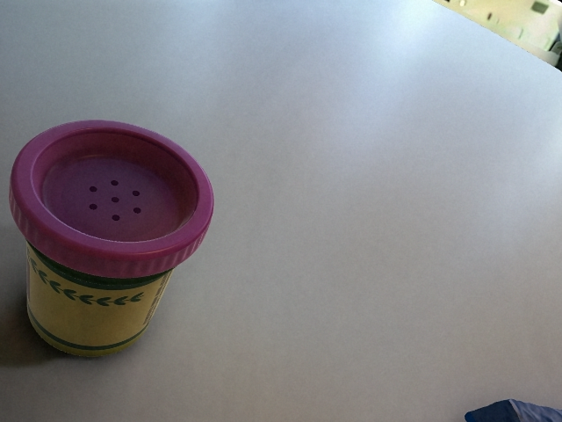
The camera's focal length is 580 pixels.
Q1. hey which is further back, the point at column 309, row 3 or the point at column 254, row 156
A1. the point at column 309, row 3

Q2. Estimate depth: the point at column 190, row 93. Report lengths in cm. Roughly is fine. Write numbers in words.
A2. twenty-nine centimetres

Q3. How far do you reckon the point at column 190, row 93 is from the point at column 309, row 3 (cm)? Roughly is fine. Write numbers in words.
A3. seventeen centimetres

